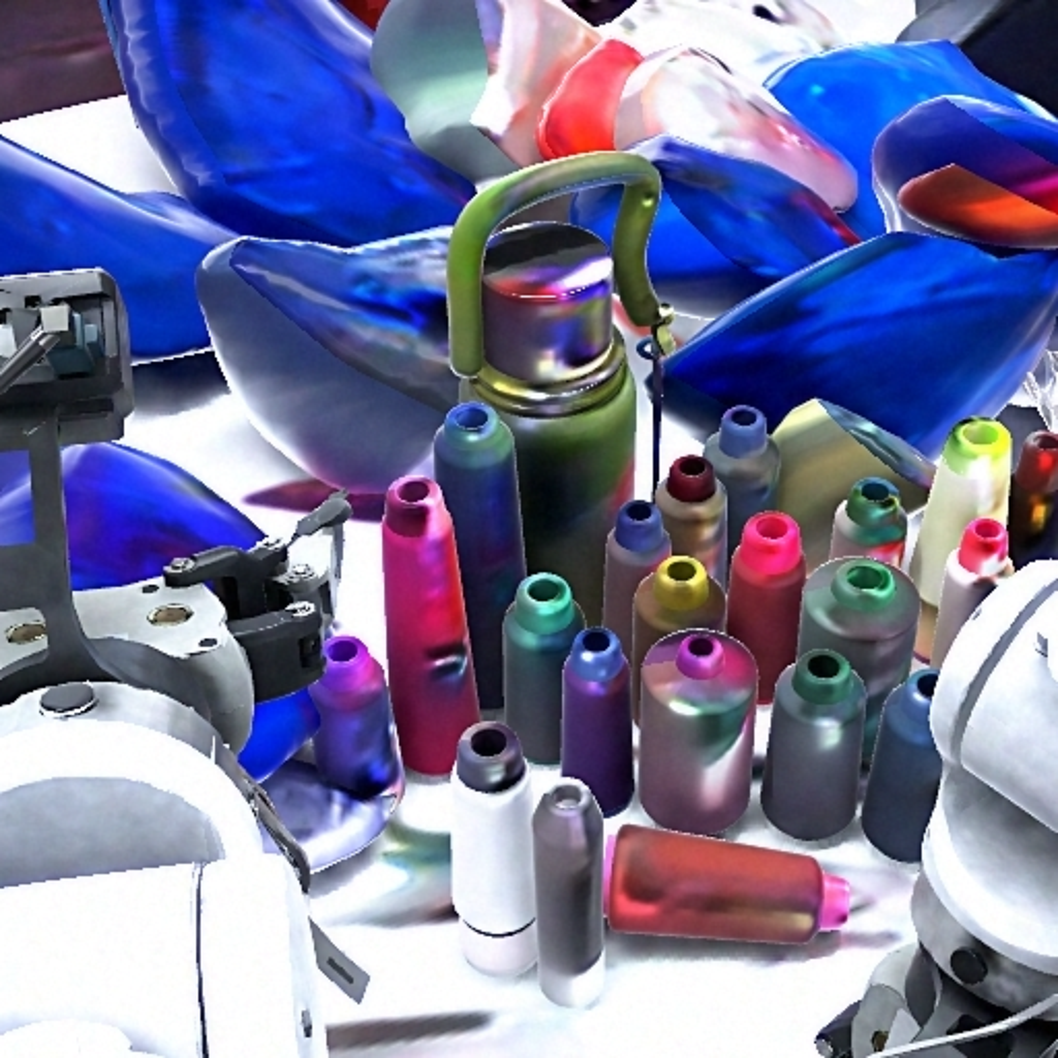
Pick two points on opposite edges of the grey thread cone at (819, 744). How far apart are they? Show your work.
Actual size ≈ 4.3 cm
Edges: (769, 740), (861, 749)
Size in the image = √((861 - 769)² + (749 - 740)²) = 92 px
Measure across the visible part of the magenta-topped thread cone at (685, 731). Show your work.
Actual size ≈ 5.5 cm
Edges: (638, 730), (754, 734)
Size in the image = √((754 - 638)² + (734 - 730)²) = 116 px
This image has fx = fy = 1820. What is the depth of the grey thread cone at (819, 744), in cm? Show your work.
Distance from the camera = focal length × actual size / size in the image = 1820 × 4.3 / 92 = 85.1 cm
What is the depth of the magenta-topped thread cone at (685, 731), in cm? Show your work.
Distance from the camera = focal length × actual size / size in the image = 1820 × 5.5 / 116 = 86.3 cm
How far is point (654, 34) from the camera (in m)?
1.389
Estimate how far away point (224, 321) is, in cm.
101.4
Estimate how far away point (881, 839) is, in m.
0.881
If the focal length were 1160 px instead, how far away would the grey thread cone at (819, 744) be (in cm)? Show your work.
Distance from the camera = focal length × actual size / size in the image = 1160 × 4.3 / 92 = 54.2 cm
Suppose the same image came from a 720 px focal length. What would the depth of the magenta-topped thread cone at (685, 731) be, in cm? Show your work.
Distance from the camera = focal length × actual size / size in the image = 720 × 5.5 / 116 = 34.1 cm
